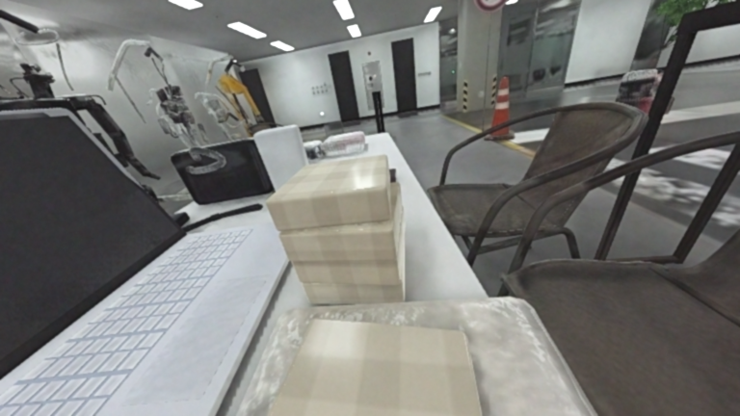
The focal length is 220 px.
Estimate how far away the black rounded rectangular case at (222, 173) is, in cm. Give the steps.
Actual size: about 13.8 cm
Edge pixels: (217, 143), (227, 201)
Apparent size = sqrt((227 - 217)^2 + (201 - 143)^2) = 59 px
Depth = focal length * actual size / apparent size = 220 * 13.8 / 59 = 51.5 cm
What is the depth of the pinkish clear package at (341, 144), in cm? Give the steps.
Actual size: about 16.1 cm
Edge pixels: (320, 147), (364, 141)
Apparent size = sqrt((364 - 320)^2 + (147 - 141)^2) = 44 px
Depth = focal length * actual size / apparent size = 220 * 16.1 / 44 = 80.5 cm
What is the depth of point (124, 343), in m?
0.21
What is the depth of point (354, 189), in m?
0.17
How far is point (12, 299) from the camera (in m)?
0.22
